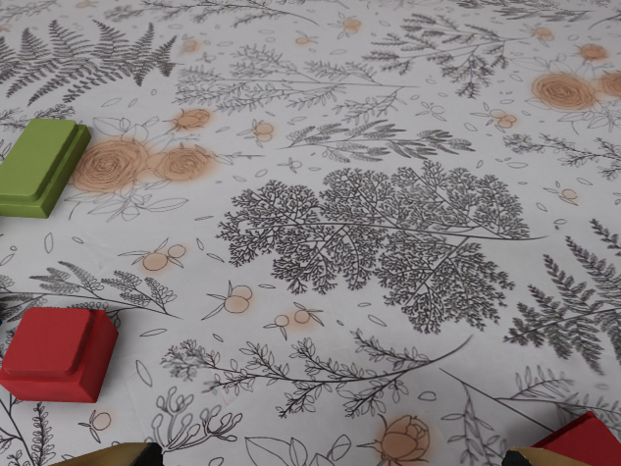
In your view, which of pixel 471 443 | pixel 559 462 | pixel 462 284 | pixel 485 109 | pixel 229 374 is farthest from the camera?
pixel 485 109

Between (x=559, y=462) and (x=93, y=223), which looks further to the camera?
(x=93, y=223)

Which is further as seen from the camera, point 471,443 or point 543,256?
point 543,256

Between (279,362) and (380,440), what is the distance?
5.2 centimetres

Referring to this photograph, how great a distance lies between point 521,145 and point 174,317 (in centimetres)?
21.4

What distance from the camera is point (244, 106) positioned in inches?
13.16

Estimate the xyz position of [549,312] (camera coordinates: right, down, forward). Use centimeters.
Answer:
(10.8, 3.6, 23.6)

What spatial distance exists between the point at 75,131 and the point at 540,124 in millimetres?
272

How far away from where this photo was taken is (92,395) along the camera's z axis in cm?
21.4

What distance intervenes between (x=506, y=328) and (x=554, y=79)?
0.645ft

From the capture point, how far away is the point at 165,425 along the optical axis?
21.1 cm

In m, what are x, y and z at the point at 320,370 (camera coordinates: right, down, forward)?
(0.004, 0.057, 0.222)

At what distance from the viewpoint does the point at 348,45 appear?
375mm

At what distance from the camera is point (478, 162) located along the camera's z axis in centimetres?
29.7

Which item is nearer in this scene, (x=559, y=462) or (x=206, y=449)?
(x=559, y=462)

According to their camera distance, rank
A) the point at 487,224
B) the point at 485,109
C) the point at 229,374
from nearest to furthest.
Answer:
the point at 229,374 < the point at 487,224 < the point at 485,109

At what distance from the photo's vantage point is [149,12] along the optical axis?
1.342 feet

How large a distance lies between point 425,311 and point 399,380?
0.04 m

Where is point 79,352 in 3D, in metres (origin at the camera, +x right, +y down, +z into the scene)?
(-0.088, 0.046, 0.207)

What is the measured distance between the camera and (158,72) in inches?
14.15

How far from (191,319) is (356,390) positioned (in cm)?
7.9

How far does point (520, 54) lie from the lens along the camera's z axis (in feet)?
1.19

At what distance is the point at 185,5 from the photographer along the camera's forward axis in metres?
0.41
